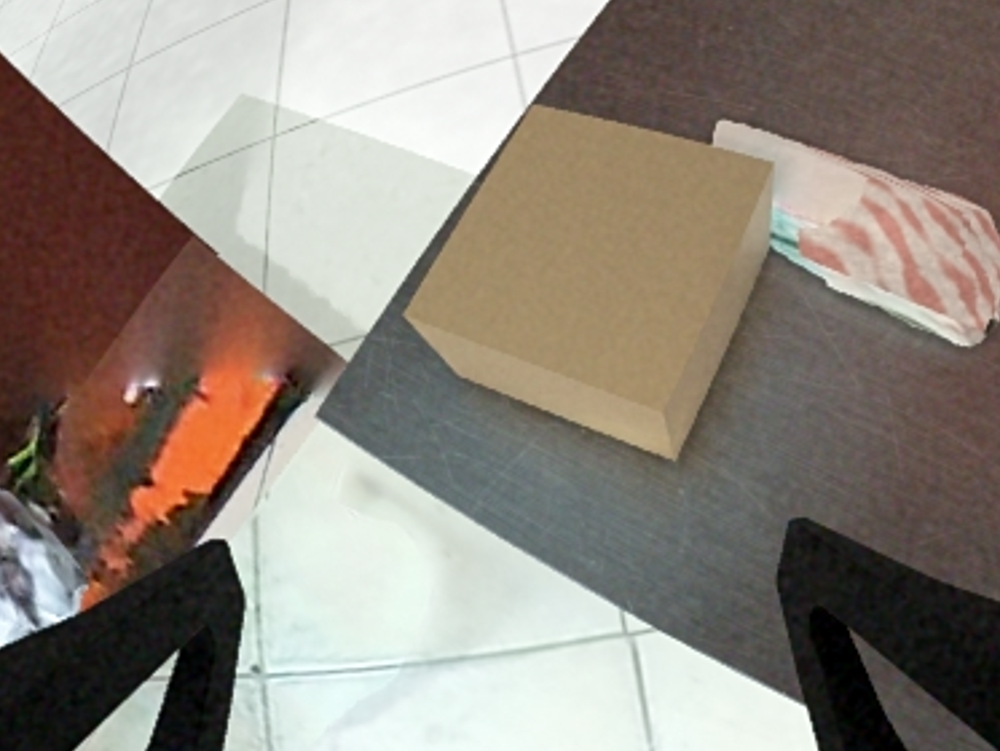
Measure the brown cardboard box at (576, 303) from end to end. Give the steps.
Actual span ~ 23.1 cm
Edges: (536, 405), (646, 129)
Span in pixels = sqrt((646 - 536)**2 + (405 - 129)**2) = 297 px
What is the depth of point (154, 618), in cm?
7.9
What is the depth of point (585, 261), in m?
0.509
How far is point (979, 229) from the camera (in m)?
0.539
